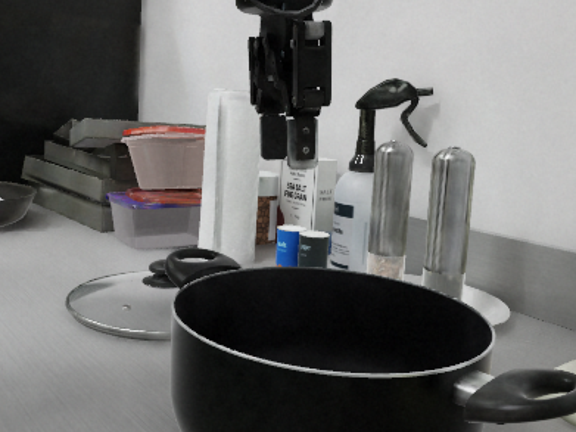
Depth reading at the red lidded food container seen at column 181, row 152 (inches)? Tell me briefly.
Roughly 42.6 inches.
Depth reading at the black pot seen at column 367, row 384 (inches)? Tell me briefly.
Roughly 15.3 inches.
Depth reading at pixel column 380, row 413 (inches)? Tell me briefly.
Roughly 15.5 inches.
